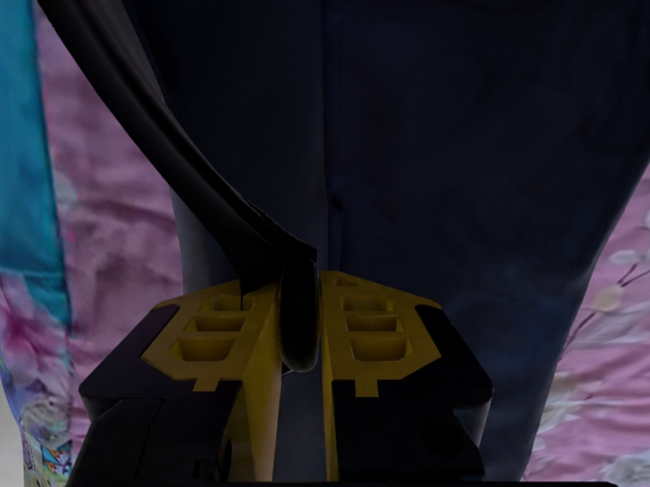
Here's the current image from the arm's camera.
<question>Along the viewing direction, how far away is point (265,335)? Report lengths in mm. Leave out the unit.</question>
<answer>113</answer>
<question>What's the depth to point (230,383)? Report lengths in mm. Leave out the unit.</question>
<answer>87</answer>
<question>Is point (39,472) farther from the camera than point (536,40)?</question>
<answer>yes</answer>
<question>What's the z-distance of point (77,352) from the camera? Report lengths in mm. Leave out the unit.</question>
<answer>377</answer>
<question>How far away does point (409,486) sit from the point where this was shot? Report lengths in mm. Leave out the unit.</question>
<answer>69</answer>
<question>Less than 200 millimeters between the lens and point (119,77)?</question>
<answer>yes</answer>
